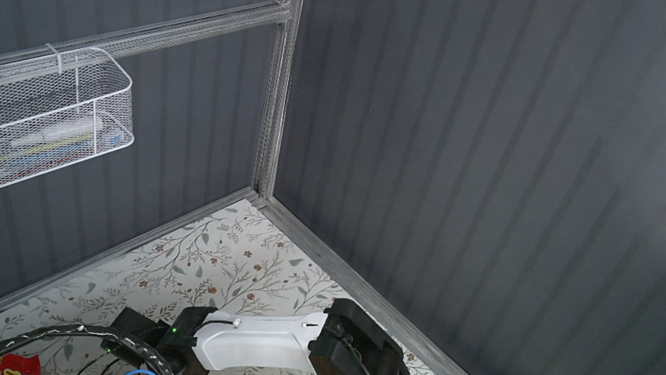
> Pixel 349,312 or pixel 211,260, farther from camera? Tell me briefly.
Pixel 211,260 is farther.
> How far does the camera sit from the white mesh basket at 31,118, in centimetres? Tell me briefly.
Roughly 78.2 centimeters.
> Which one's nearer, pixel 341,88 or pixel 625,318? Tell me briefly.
It looks like pixel 625,318 is nearer.
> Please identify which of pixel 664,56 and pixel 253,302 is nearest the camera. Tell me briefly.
Pixel 664,56 is closer.
